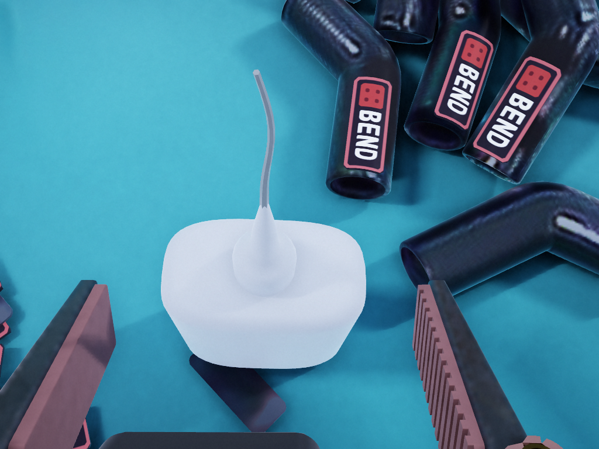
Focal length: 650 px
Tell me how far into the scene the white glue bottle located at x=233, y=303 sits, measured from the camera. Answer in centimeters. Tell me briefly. 15.2 cm or so.
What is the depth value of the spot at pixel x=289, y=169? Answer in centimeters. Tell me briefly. Approximately 23.8 cm.
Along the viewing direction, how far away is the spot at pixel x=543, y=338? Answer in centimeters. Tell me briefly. Depth: 21.8 cm.
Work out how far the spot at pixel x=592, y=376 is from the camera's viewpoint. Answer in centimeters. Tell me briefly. Somewhere near 21.4 cm.
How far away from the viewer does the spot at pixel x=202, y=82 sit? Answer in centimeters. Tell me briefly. The spot at pixel x=202, y=82 sits about 24.9 cm away.
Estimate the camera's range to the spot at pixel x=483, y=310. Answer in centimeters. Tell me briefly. I'd say 22.1 cm.
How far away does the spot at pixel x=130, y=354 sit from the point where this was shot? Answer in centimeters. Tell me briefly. The camera is 21.6 cm from the spot at pixel x=130, y=354.
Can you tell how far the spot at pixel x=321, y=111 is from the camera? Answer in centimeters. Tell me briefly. Around 24.5 cm.
